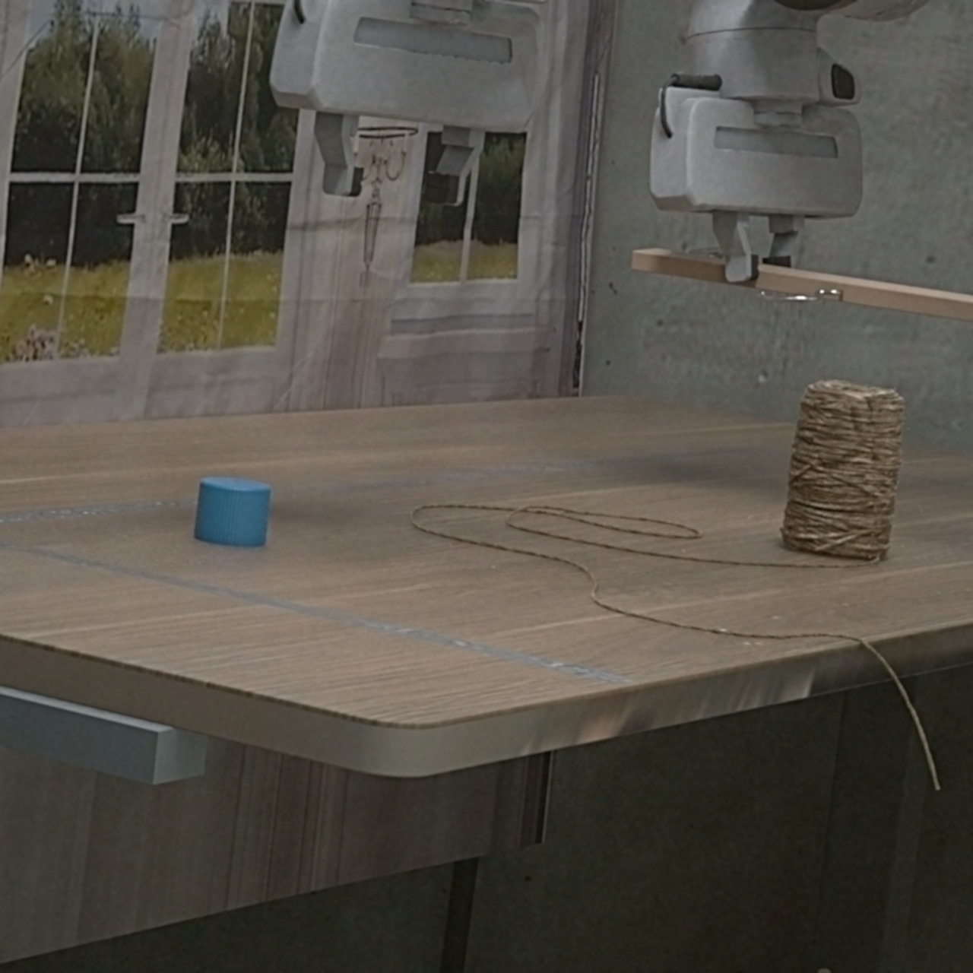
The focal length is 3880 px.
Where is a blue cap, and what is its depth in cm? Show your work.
Pixel: (220, 523)
Edge pixels: (196, 508), (269, 516)
Size in pixels = sqrt((269 - 196)^2 + (516 - 508)^2) = 73 px
Physical size ≈ 4.1 cm
Distance from the camera = focal length * physical size / size in pixels = 3880 * 4.1 / 73 = 217.9 cm
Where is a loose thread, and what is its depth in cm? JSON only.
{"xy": [609, 607], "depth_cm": 212.2}
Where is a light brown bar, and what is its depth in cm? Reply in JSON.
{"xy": [709, 267], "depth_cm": 265.6}
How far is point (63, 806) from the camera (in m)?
2.778
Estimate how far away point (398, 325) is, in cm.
305.1
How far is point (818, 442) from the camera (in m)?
2.435
